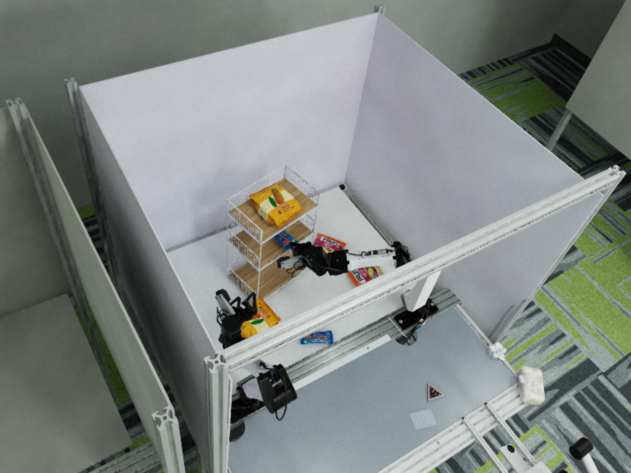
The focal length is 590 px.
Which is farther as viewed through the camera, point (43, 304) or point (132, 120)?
point (43, 304)

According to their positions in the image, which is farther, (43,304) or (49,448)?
(43,304)

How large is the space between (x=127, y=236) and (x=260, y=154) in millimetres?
772

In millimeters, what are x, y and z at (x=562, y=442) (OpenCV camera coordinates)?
(1281, 1068, 3068)

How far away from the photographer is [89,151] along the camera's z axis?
1.995m

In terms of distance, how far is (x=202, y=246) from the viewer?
2619 mm

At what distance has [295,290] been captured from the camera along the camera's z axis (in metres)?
2.536

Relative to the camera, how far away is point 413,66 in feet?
7.353

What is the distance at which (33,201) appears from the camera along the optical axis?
199.3 cm

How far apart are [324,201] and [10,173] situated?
1.434 meters

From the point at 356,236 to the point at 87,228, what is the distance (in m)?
1.738

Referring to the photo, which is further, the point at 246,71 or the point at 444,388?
the point at 444,388

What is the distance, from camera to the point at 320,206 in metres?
2.859

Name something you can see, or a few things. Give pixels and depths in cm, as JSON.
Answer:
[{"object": "orange candy bag", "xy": [274, 201], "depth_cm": 219.4}, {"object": "white wire shelf", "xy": [259, 267], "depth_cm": 226.1}]

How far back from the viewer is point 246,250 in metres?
2.325

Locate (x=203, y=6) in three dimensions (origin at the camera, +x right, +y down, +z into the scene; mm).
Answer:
(-592, -1217, 3124)

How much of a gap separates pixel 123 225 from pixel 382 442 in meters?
1.191

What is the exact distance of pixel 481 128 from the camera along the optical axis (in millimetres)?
2085
